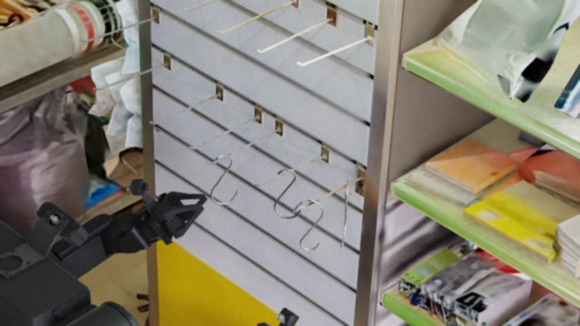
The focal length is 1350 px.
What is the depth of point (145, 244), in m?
2.740
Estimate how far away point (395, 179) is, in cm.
256.7
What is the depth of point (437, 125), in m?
2.594
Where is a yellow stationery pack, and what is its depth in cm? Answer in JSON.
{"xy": [531, 219], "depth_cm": 244.3}
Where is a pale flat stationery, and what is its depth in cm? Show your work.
Position in the image: (416, 176)
Edges: (411, 172), (474, 199)
Span in pixels = sqrt((474 - 411)**2 + (199 - 172)**2) = 69 px
True span ~ 13.6 cm
Depth = focal length * true span / span in pixels = 1350 * 13.6 / 69 = 266.1 cm
